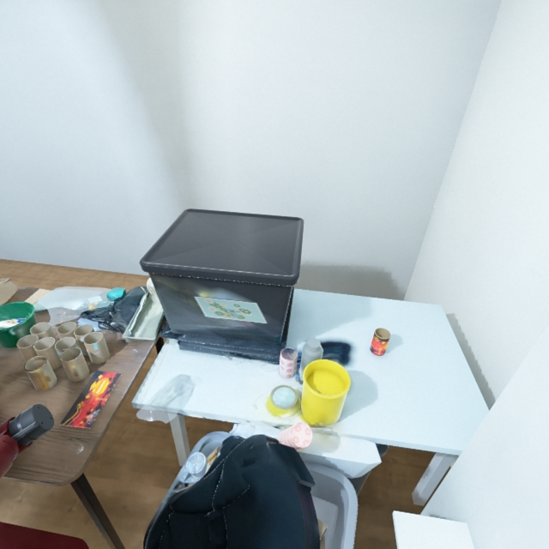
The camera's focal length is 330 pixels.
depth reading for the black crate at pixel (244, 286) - 1.06 metres
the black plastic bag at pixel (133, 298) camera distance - 1.38 metres
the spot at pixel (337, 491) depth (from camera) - 1.01 metres
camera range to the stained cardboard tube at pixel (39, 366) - 1.08 metres
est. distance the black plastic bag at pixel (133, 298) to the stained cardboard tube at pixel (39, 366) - 0.40 metres
